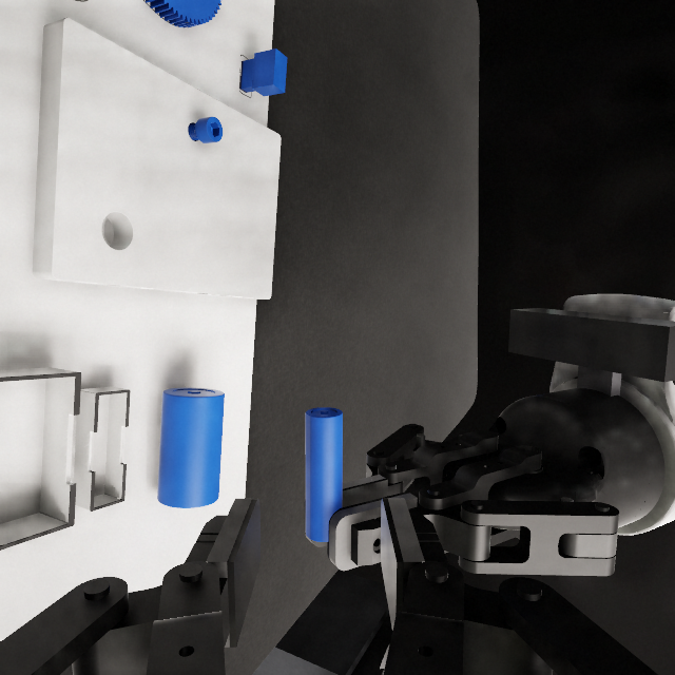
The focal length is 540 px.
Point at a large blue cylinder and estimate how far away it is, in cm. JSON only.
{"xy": [186, 484], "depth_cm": 28.0}
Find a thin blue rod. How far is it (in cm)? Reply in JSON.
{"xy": [331, 445], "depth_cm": 20.1}
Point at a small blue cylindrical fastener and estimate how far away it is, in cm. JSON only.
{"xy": [204, 132], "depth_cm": 27.3}
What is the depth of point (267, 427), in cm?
39.4
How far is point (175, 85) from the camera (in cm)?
27.0
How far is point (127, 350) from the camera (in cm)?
27.3
